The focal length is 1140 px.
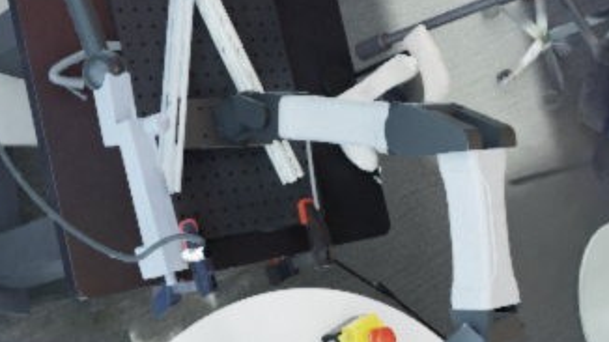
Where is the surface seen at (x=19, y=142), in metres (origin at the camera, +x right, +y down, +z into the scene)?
(-0.546, -0.054, 2.161)

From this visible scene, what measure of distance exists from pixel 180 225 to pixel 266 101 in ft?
0.676

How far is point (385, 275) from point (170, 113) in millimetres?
1566

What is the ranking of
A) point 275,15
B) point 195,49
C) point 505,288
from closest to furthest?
point 505,288
point 195,49
point 275,15

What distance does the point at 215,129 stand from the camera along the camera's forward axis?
160.7 cm

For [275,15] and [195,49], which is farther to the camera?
[275,15]

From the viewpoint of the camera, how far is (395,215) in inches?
122.76

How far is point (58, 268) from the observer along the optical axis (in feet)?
6.565

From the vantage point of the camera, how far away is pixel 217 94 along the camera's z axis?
166.2cm

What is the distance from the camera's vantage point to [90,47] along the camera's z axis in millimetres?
1028

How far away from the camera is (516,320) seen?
4.318 ft

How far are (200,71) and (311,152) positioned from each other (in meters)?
0.206

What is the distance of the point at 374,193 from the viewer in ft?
6.066

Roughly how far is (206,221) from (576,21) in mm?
595

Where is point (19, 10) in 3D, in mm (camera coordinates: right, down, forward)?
(-374, -211, 1483)

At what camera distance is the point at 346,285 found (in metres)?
2.932

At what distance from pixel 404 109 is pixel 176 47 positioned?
40.9cm

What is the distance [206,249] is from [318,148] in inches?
32.54

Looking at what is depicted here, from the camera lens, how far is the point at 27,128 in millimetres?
2178

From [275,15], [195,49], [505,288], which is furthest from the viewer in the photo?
[275,15]

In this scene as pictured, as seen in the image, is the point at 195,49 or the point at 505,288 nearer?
the point at 505,288

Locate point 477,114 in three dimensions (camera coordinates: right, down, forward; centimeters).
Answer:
(20.2, -6.5, 135.3)
